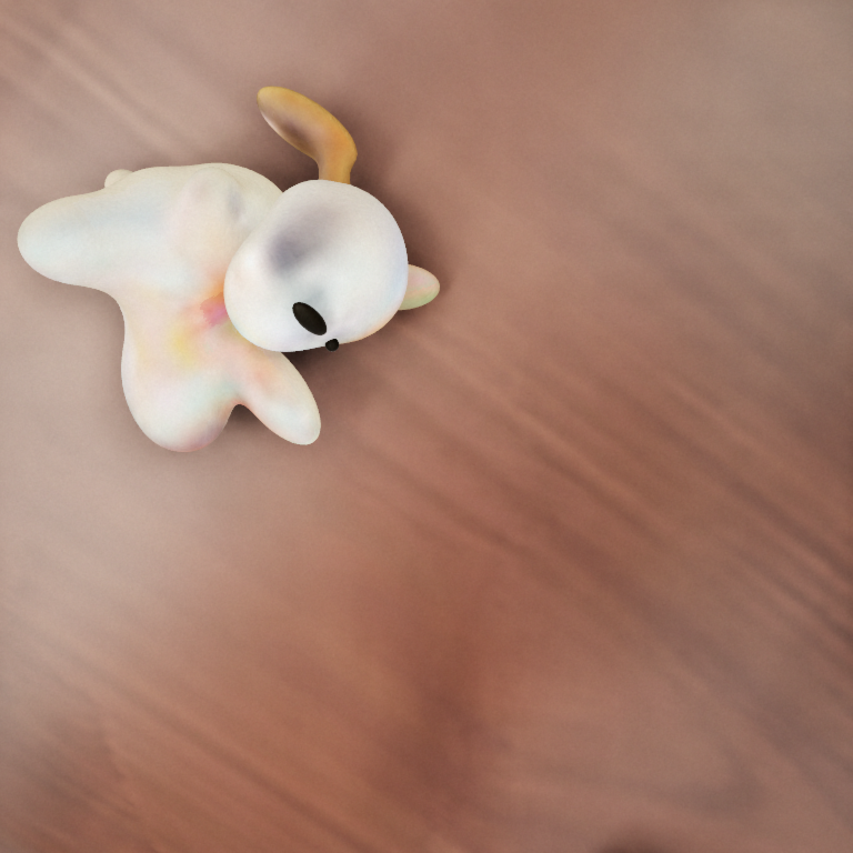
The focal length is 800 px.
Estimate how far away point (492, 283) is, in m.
0.163
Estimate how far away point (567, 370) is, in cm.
16.6
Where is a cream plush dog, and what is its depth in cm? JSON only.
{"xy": [250, 269], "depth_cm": 13.2}
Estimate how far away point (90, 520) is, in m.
0.174
